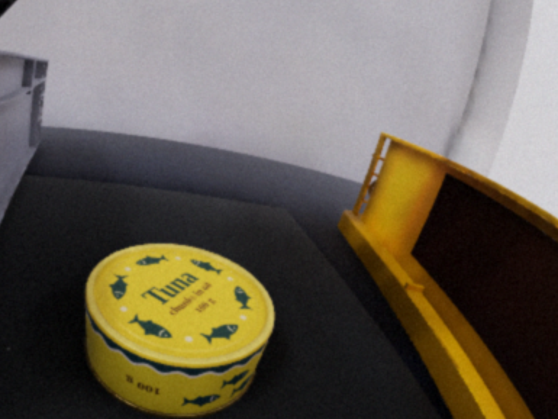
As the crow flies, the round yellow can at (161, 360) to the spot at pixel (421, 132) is 0.81m.
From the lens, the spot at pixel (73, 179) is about 0.26m away.
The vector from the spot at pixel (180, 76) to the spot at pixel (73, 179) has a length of 0.34m.
